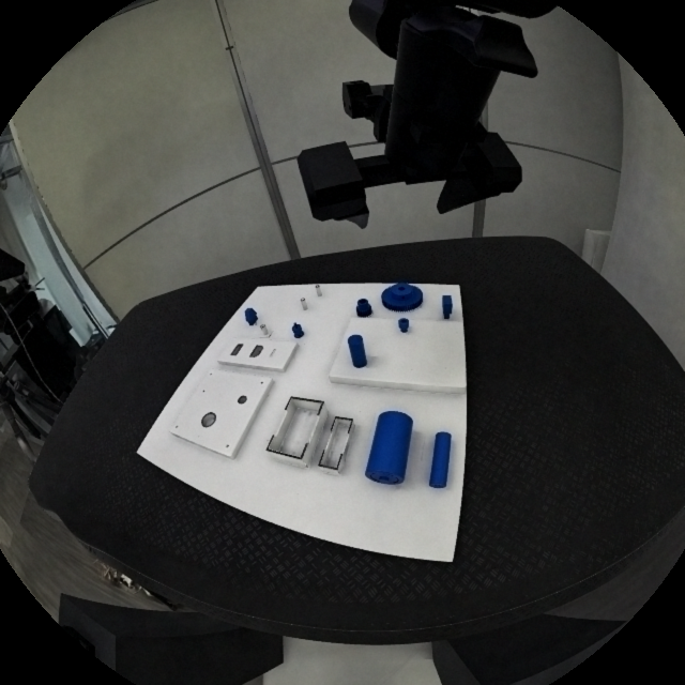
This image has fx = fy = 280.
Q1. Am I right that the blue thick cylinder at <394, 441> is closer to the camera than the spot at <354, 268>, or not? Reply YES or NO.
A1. YES

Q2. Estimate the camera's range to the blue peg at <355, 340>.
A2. Approximately 11.3 inches.

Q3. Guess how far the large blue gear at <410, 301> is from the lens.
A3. 15.2 inches from the camera.

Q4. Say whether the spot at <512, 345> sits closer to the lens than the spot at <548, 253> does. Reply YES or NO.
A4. YES

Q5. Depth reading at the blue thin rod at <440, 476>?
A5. The camera is 7.8 inches from the blue thin rod at <440, 476>.

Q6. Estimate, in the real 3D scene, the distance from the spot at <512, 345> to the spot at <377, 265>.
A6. It comes to 11.8 inches.

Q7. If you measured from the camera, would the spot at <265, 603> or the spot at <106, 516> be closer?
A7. The spot at <265, 603> is closer.

